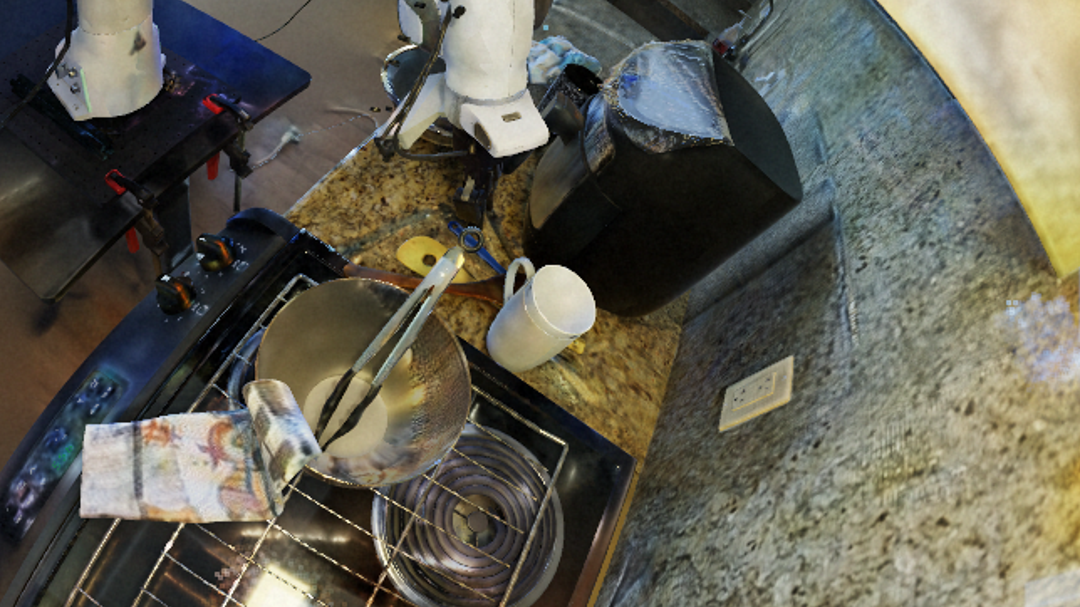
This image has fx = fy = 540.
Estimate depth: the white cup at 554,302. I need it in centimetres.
67.6
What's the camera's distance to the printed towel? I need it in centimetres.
44.5
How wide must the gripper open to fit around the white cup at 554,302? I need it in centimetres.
9.1
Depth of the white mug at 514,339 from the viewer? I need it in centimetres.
63.7
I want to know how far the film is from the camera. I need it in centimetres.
56.3
